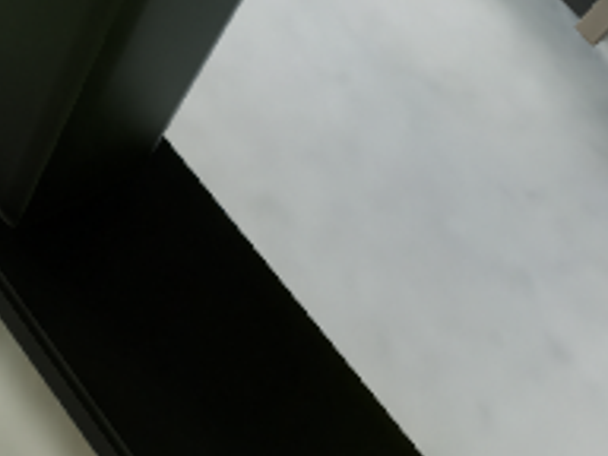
Input: Where along the depth axis is the spot at (349, 204), counting from the camera?
[A] 16.4 in [B] 25.6 in
Output: A
Input: How far does the camera sit from the spot at (587, 17)?
[A] 12.5 in [B] 7.8 in [C] 20.0 in [D] 4.9 in
Output: C
Input: Of the spot at (441, 267) and the spot at (99, 299), which one is farther from the camera?
[A] the spot at (441, 267) [B] the spot at (99, 299)
Output: A
Input: Depth to the spot at (102, 248), please.
[A] 6.0 in [B] 12.4 in
Output: B
